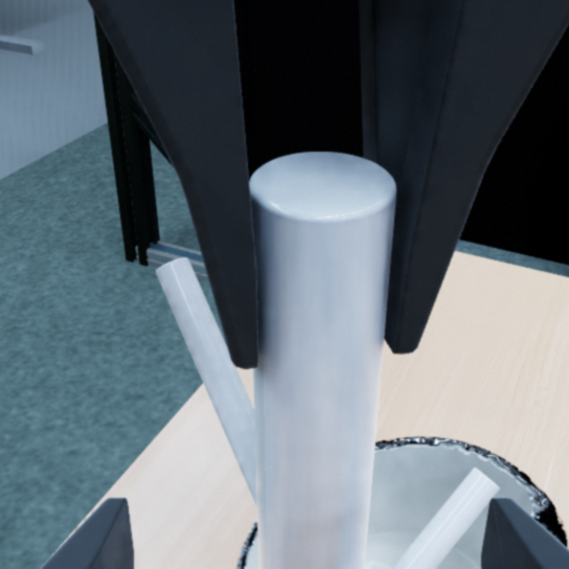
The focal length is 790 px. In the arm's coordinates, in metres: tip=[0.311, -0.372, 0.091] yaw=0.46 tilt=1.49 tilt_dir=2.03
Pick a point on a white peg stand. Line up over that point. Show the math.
White peg stand: pixel (283, 445)
Going straight down, the gripper lands: below the picture
Error right in the picture ≈ -0.004 m
Error up in the picture ≈ 0.008 m
Picture right, in the arm's axes = (cos(yaw), sin(yaw)) = (cos(0.46), sin(0.46)) = (0.896, 0.444)
Picture up, in the arm's axes = (-sin(yaw), cos(yaw)) = (-0.444, 0.896)
Move = error right · picture right + error up · picture up = -0.004 · (0.896, 0.444) + 0.008 · (-0.444, 0.896) = (-0.007, 0.005) m
New position = tip + move = (0.311, -0.372) + (-0.007, 0.005) = (0.304, -0.367) m
Distance to move = √((-0.007)² + 0.005²) = 0.009 m
Already lined up (within 0.02 m)? 0.009 < 0.02, so yes
